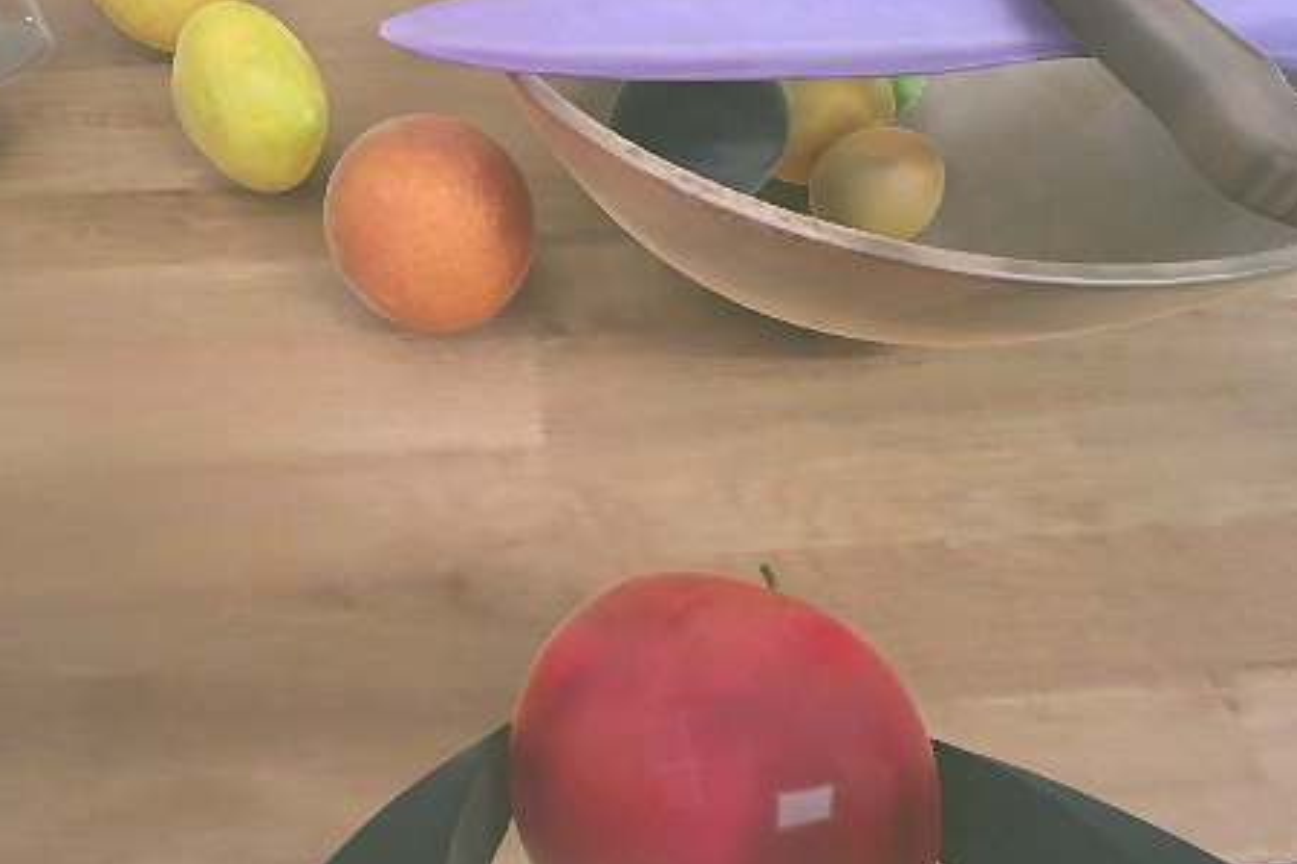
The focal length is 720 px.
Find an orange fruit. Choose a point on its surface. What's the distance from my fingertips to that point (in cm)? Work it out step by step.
Where the fingertips would meet: pixel (702, 760), depth ≈ 14.9 cm
Orange fruit: pixel (431, 209), depth ≈ 23.6 cm
Forward = object depth - fingertip depth = 23.6 - 14.9 = 8.7 cm
Right of the fingertips ≈ -7.4 cm
Down from the fingertips ≈ -14.4 cm
Total distance = √(forward² + right² + down²) = √(8.7² + (-7.4)² + (-14.4)²) = 18.4 cm
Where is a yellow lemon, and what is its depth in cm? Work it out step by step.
Position in the image: (235, 122)
Edge pixels: (198, 147), (300, 44)
Apparent size = √((300 - 198)² + (147 - 44)²) = 145 px
Real size ≈ 6.2 cm
Depth = focal length × real size / apparent size = 720 × 6.2 / 145 = 30.8 cm
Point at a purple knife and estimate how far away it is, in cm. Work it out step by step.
Position in the image: (844, 15)
Edge pixels: (378, 39), (1047, 9)
Apparent size = √((1047 - 378)² + (39 - 9)²) = 670 px
Real size ≈ 19.6 cm
Depth = focal length × real size / apparent size = 720 × 19.6 / 670 = 21.1 cm
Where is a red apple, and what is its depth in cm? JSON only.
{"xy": [746, 804], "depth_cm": 10.2}
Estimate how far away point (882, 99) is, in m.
0.304
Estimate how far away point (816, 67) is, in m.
0.195
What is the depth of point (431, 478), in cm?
25.9
